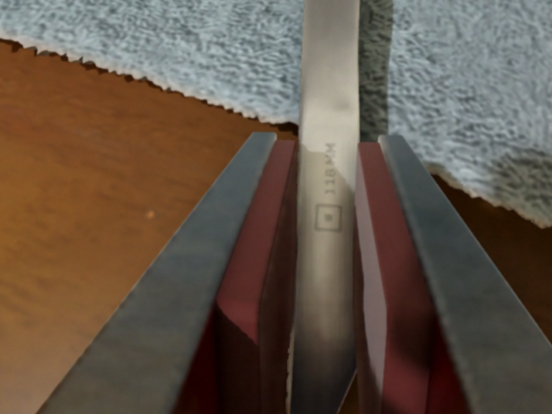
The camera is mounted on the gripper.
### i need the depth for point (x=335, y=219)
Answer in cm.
It's about 8 cm away.

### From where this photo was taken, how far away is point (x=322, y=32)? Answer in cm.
Depth: 9 cm.

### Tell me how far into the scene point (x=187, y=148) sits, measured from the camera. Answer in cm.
I'd say 12 cm.

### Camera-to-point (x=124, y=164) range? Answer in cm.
It's about 12 cm away.

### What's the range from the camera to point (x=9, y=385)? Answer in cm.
Depth: 11 cm.

